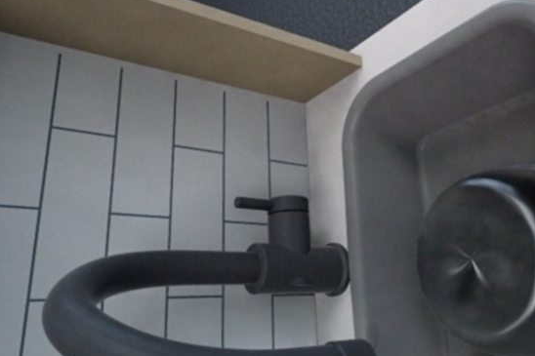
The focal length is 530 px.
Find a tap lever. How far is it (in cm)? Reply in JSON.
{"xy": [253, 204], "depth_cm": 34.7}
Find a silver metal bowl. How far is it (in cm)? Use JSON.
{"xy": [519, 221], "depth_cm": 27.9}
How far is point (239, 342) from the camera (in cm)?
34.2
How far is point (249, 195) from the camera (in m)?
0.382
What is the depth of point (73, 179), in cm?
31.2
